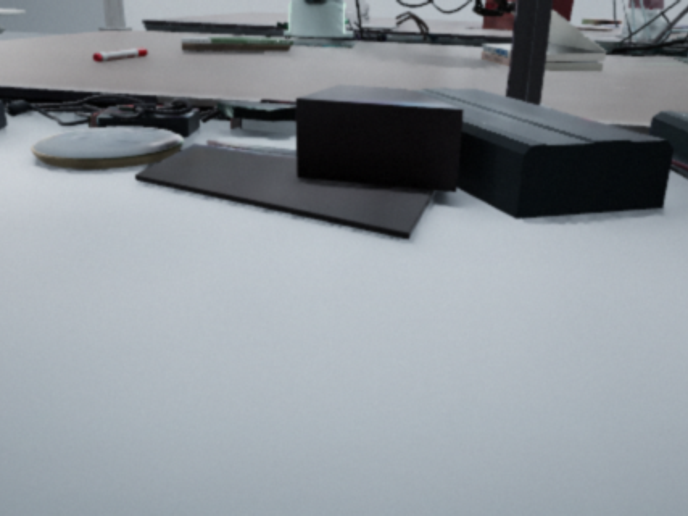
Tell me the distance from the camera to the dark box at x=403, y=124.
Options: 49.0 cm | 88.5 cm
49.0 cm

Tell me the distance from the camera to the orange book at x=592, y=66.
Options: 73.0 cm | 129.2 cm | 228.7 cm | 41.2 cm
129.2 cm

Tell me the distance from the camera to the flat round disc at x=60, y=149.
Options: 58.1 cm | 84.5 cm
58.1 cm

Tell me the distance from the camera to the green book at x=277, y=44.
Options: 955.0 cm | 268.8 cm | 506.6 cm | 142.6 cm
142.6 cm

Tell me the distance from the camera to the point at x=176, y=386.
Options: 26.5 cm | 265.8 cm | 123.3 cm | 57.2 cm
26.5 cm

